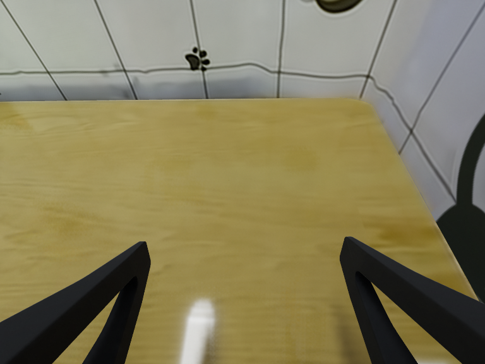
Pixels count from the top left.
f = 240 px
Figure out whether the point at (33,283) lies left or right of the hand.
Left, that's it.
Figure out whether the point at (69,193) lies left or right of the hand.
Left, that's it.
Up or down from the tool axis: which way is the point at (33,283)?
The gripper should go down.
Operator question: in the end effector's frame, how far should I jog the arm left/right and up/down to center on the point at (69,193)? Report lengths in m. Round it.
You'd move 0.19 meters left and 0.06 meters down.
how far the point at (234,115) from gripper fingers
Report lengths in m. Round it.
approx 0.27 meters
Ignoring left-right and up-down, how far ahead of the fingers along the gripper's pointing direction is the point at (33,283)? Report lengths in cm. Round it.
6 centimeters ahead.
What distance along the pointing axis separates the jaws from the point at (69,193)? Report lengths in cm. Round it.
Approximately 15 centimeters.
